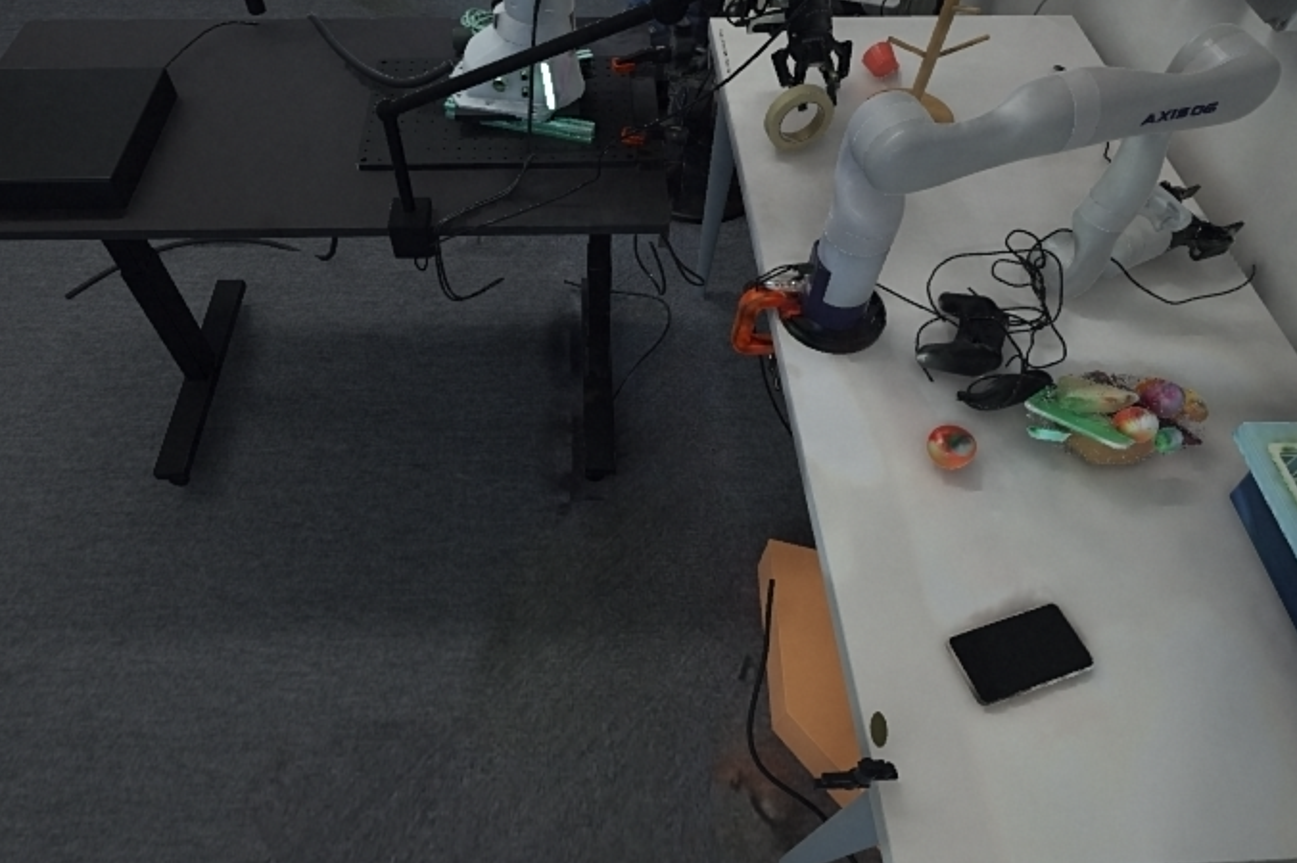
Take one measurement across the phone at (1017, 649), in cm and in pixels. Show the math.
Physical size ≈ 8.4 cm
Opposite edges: (1007, 616), (1031, 690)
Size in the image = √((1031 − 1007)² + (690 − 616)²) = 78 px
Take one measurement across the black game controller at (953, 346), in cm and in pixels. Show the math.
Physical size ≈ 9.9 cm
Opposite edges: (927, 344), (1001, 350)
Size in the image = √((1001 − 927)² + (350 − 344)²) = 74 px
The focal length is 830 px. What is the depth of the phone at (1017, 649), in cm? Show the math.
Depth = focal length × physical size / size in the image = 830 × 8.4 / 78 = 89.4 cm
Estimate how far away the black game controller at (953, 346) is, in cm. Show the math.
Depth = focal length × physical size / size in the image = 830 × 9.9 / 74 = 111.0 cm
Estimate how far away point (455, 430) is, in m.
2.001
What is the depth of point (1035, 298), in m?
1.272
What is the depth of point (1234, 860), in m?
0.840
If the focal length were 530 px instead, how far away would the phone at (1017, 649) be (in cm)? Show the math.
Depth = focal length × physical size / size in the image = 530 × 8.4 / 78 = 57.1 cm
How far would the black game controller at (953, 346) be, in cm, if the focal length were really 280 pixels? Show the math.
Depth = focal length × physical size / size in the image = 280 × 9.9 / 74 = 37.5 cm
